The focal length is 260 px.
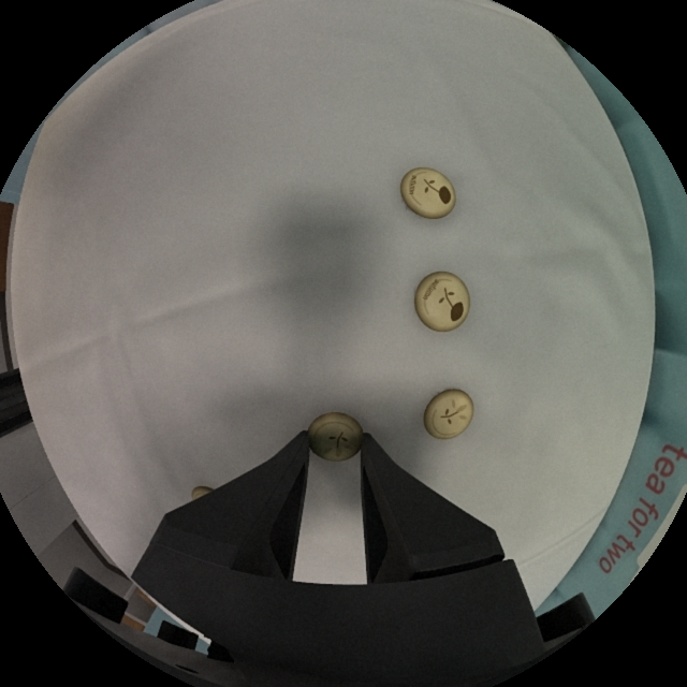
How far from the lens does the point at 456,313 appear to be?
0.10 m

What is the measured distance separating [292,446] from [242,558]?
0.05 metres

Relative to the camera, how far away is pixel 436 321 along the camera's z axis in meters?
0.10

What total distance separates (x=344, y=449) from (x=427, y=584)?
3.15 inches

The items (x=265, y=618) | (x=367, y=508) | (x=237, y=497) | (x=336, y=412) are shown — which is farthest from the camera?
(x=336, y=412)

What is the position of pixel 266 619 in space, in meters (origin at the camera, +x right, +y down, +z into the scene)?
(-0.012, 0.042, 0.022)

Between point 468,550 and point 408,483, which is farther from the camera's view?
point 408,483

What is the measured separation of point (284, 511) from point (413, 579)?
6.5cm

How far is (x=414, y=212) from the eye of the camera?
9.3 centimetres

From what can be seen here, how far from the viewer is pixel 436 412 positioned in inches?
4.10

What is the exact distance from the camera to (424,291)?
0.10m

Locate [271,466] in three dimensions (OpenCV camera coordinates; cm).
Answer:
(-2.1, 3.6, 6.8)

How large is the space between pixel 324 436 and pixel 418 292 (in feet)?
0.23

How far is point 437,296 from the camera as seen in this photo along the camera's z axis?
0.316 feet

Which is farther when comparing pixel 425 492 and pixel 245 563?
pixel 425 492

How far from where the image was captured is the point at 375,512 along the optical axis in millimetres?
82

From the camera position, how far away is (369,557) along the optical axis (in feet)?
0.23
